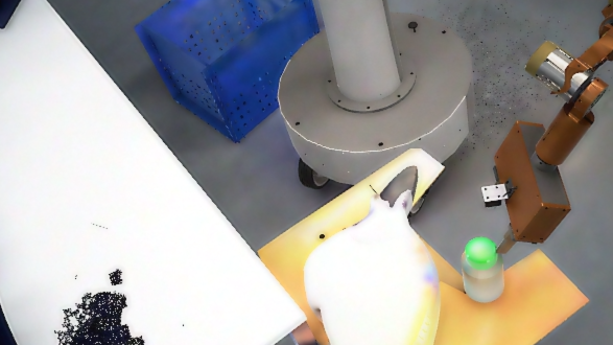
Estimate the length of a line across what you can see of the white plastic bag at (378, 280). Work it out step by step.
Actual size ~ 21.4 cm
Opposite edges: (306, 293), (437, 271)
Size in the image = sqrt((437 - 306)**2 + (293 - 271)**2) = 133 px
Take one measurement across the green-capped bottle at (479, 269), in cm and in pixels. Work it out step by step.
Actual size ~ 6.5 cm
Opposite edges: (462, 270), (503, 268)
Size in the image = sqrt((503 - 462)**2 + (270 - 268)**2) = 41 px
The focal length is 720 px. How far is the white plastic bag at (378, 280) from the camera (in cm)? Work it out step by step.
Distance = focal length * actual size / size in the image = 720 * 21.4 / 133 = 115.8 cm
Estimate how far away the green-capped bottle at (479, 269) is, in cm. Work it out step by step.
Distance = focal length * actual size / size in the image = 720 * 6.5 / 41 = 114.1 cm
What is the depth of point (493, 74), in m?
2.359
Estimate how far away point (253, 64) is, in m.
2.263
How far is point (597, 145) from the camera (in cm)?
209.8
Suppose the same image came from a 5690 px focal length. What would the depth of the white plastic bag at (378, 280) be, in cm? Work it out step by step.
Distance = focal length * actual size / size in the image = 5690 * 21.4 / 133 = 915.5 cm
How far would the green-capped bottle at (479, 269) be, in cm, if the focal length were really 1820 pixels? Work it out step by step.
Distance = focal length * actual size / size in the image = 1820 * 6.5 / 41 = 288.5 cm
